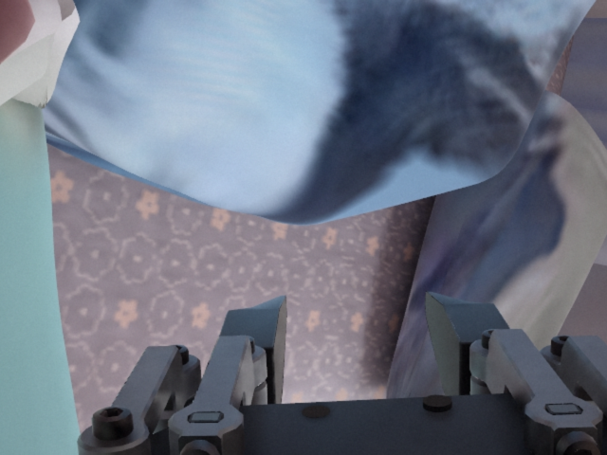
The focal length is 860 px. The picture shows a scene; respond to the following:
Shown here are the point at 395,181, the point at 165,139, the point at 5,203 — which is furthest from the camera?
the point at 395,181

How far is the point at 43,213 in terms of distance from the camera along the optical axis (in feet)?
1.486

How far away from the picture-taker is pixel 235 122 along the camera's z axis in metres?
0.622

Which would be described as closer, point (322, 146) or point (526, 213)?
point (322, 146)

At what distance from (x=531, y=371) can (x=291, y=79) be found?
52.4cm

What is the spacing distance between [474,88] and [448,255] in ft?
0.955

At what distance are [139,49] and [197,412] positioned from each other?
44.1 centimetres

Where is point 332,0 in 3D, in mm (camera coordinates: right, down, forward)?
(22, -170, 642)

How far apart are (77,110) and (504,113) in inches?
20.55

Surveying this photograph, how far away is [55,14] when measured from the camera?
383 millimetres

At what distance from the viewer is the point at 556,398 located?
0.128 meters

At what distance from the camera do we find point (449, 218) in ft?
3.583

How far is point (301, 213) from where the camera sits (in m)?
0.777

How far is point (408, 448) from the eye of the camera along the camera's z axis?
0.127 metres

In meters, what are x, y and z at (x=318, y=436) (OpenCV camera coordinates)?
(0.002, 0.032, 0.133)

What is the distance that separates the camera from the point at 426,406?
140 millimetres

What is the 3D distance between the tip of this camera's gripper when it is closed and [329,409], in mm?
96

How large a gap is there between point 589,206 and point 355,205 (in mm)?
418

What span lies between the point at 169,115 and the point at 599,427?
48.9cm

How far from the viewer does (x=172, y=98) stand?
573mm

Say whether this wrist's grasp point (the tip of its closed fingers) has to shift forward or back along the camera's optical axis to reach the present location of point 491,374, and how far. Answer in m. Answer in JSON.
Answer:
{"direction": "back", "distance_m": 0.077}

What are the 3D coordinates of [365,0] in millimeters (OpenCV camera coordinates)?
(49, -179, 677)

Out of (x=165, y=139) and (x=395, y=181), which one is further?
(x=395, y=181)

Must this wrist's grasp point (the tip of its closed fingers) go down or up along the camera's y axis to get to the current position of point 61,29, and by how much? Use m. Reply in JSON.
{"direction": "up", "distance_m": 0.111}

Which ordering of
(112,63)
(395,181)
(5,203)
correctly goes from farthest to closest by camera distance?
(395,181) > (112,63) > (5,203)

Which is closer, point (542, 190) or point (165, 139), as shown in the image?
point (165, 139)

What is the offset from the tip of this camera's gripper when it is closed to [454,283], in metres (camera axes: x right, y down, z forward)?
(0.175, 0.050, 0.838)
